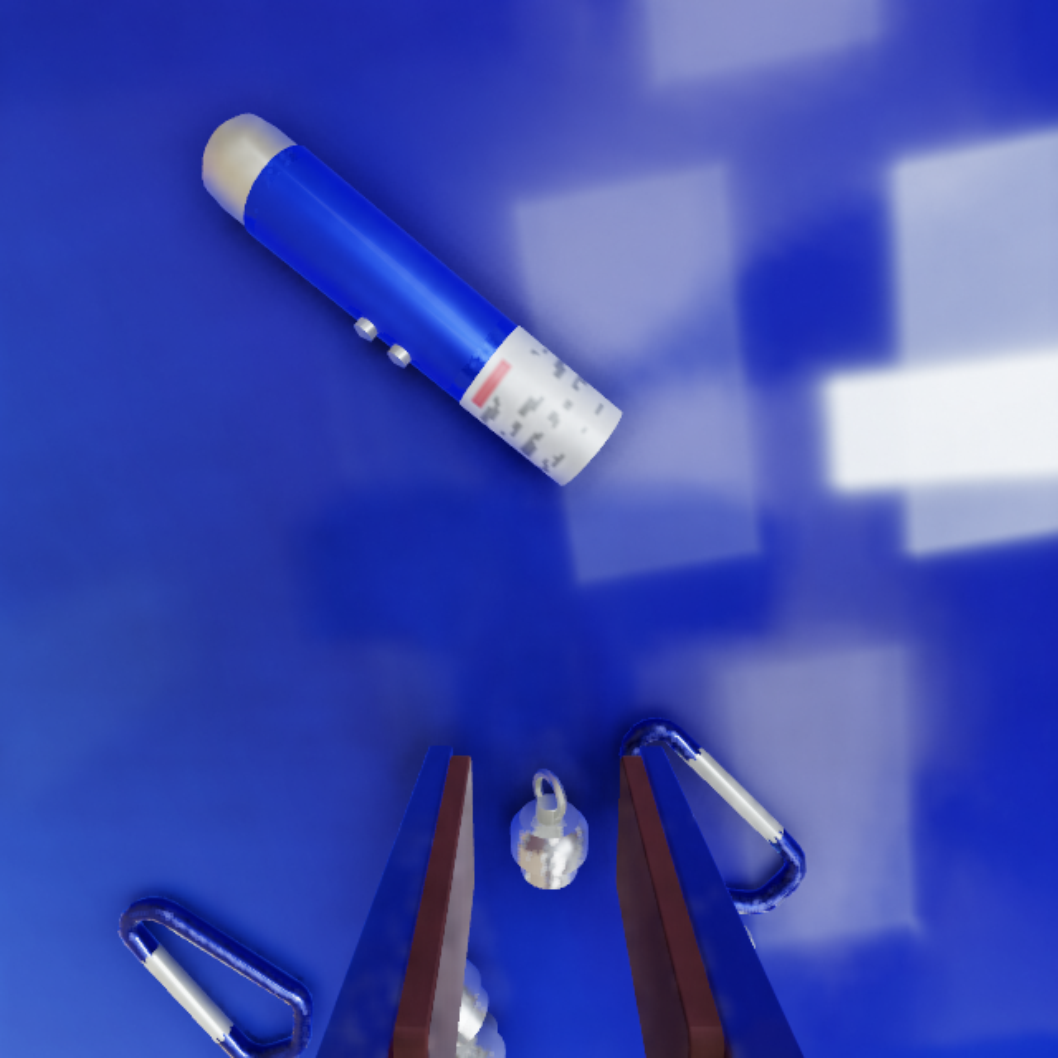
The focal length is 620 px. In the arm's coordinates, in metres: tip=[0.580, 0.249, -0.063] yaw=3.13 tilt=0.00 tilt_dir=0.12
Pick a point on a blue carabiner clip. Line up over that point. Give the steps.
Blue carabiner clip: pixel (223, 1029)
Spot straight below the gripper: (543, 764)
Offset right in the image ≈ -0.062 m
Offset up in the image ≈ -0.058 m
Image right, in the arm's axes = (cos(yaw), sin(yaw)) = (cos(3.13), sin(3.13)) = (-1.000, 0.012)
Image up, in the arm's axes = (-sin(yaw), cos(yaw)) = (-0.012, -1.000)
Move = offset right * image right + offset up * image up = -0.062 * (-1.000, 0.012) + (-0.058) * (-0.012, -1.000) = (0.063, 0.057) m
Goal = tip + move = (0.580, 0.249) + (0.063, 0.057) = (0.643, 0.306) m
Distance to move = sqrt(0.063^2 + 0.057^2) = 0.085 m
Already lined up (within 0.02 m)? 0.085 >= 0.02, so no
